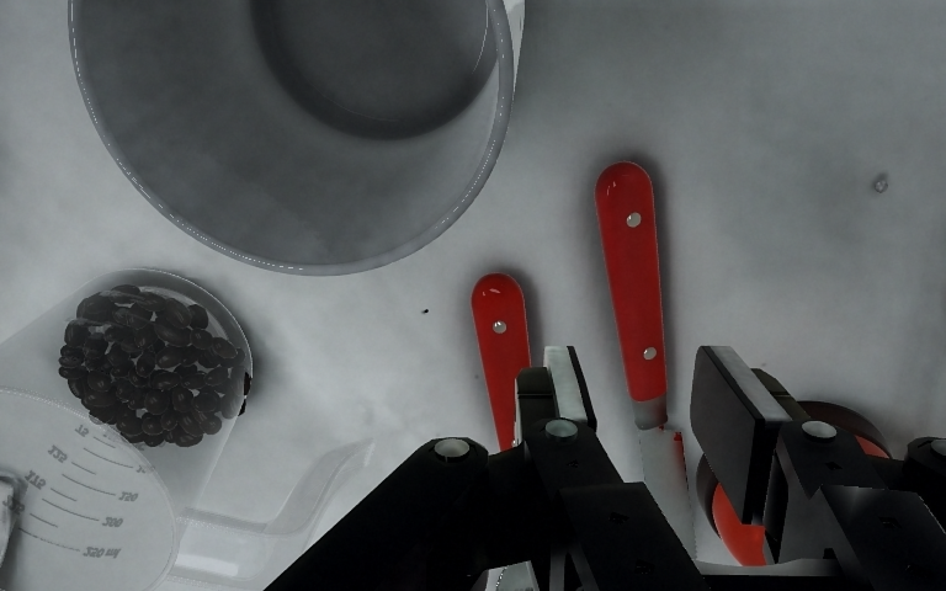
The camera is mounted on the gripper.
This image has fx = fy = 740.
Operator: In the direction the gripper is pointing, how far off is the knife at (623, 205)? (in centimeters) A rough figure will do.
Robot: 7 centimeters
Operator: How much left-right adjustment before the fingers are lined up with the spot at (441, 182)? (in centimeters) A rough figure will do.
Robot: Left 4 centimeters
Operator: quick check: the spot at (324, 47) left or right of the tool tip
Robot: Left
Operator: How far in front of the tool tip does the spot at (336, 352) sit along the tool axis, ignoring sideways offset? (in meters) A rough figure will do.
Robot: 0.10 meters
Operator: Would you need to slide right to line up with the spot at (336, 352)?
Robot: No
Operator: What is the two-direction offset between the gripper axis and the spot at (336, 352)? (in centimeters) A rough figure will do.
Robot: Left 9 centimeters; down 3 centimeters
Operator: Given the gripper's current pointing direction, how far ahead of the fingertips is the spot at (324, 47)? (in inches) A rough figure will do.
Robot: 3 inches
